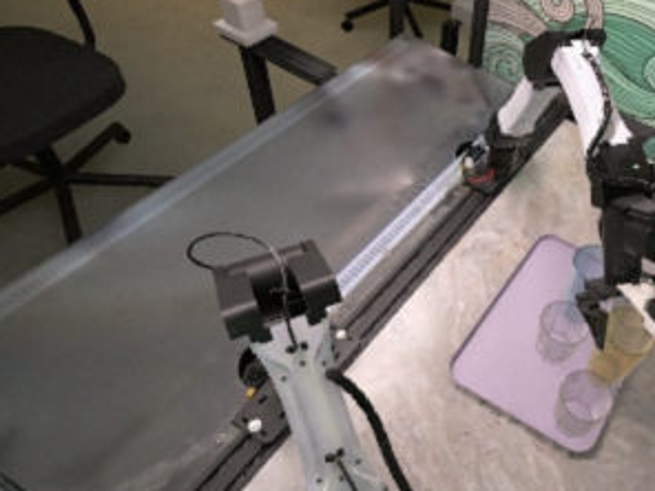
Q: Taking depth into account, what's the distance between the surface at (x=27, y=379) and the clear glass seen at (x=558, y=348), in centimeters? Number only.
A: 76.2
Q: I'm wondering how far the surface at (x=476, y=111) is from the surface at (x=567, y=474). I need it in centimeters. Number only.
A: 85.5
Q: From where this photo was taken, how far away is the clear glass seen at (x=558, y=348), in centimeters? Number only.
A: 82.0
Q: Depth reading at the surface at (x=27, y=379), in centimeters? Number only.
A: 100.1
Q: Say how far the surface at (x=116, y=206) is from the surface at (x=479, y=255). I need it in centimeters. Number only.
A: 153.5
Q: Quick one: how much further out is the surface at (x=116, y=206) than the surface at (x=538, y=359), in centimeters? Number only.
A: 137.7
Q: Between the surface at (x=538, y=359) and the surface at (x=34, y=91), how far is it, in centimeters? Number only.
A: 157.7
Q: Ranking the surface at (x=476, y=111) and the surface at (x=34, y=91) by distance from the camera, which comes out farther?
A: surface at (x=34, y=91)
